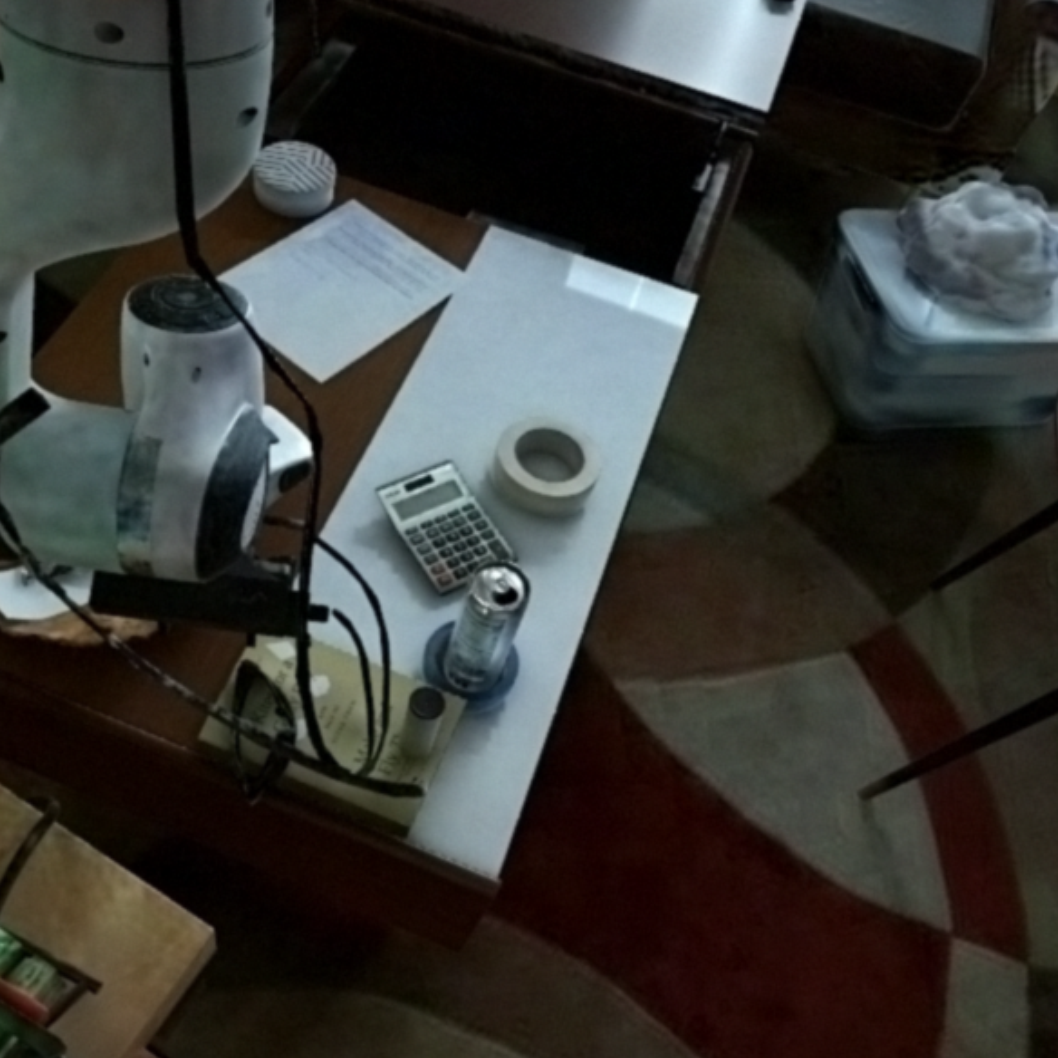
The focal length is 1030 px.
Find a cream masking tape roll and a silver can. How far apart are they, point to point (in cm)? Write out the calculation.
Cream masking tape roll: pixel (519, 437), depth ≈ 115.3 cm
Silver can: pixel (470, 654), depth ≈ 95.8 cm
Difference in the image plane ≈ 24.9 cm
Depth difference = 115.3 − 95.8 = 19.5 cm
Straight-line distance = √(difference in the image plane² + depth difference²) = √(24.9² + 19.5²) = 31.6 cm
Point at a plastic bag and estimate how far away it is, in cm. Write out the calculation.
Location: (946, 236)
Edges: (969, 309), (998, 181)
Size in pixels = √((998 − 969)² + (309 − 181)²) = 131 px
Actual size ≈ 22.4 cm
Depth = focal length × actual size / size in pixels = 1030 × 22.4 / 131 = 176.1 cm
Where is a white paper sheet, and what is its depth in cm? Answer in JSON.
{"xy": [276, 287], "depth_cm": 129.6}
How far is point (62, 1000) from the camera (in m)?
0.511
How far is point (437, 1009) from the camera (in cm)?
124.8
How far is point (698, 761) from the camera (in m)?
1.465
